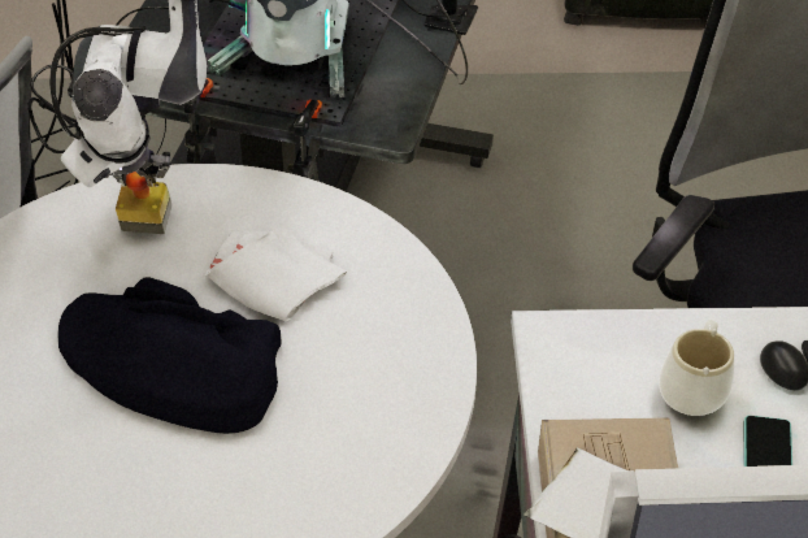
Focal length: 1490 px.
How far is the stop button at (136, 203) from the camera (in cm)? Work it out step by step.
Actual span ≈ 8.7 cm
Edge pixels: (118, 198), (169, 212)
Span in the image = √((169 - 118)² + (212 - 198)²) = 53 px
Depth = focal length × actual span / span in the image = 1490 × 8.7 / 53 = 244.6 cm
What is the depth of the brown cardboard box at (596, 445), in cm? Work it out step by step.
Actual span ≈ 19.1 cm
Edge pixels: (537, 456), (671, 433)
Span in the image = √((671 - 537)² + (456 - 433)²) = 136 px
Depth = focal length × actual span / span in the image = 1490 × 19.1 / 136 = 209.3 cm
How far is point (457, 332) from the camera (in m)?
2.329
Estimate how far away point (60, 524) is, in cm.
206.4
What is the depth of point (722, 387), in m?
2.176
